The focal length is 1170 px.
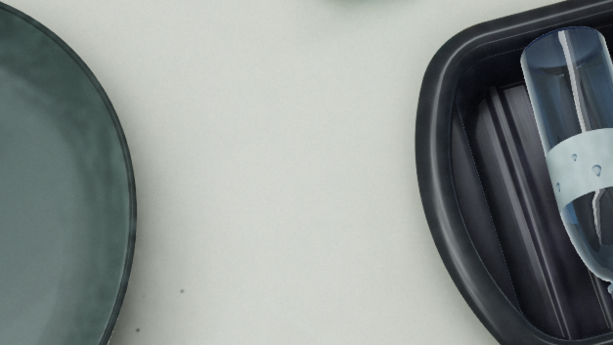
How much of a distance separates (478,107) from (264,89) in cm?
9.5

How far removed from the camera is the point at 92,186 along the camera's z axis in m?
0.503

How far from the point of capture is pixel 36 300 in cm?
48.7

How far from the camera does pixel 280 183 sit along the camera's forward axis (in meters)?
0.499

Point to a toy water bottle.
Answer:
(595, 227)

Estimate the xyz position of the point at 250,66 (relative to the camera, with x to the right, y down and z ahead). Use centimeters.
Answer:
(-2.5, -4.7, 52.5)

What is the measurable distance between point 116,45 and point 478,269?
0.673 feet

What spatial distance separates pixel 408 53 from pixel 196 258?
0.129 meters

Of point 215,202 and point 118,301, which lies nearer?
point 118,301

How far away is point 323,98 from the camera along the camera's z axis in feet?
1.683

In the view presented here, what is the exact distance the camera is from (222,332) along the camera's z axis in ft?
1.561

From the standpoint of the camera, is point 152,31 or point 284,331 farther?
point 152,31

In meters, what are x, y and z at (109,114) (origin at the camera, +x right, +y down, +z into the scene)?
(-0.080, -0.024, 0.483)

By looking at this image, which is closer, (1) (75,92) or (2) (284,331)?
(2) (284,331)

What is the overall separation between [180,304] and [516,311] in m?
0.140

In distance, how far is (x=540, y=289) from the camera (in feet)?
1.509

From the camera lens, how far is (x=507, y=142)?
1.596ft

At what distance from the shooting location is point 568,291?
0.457 metres
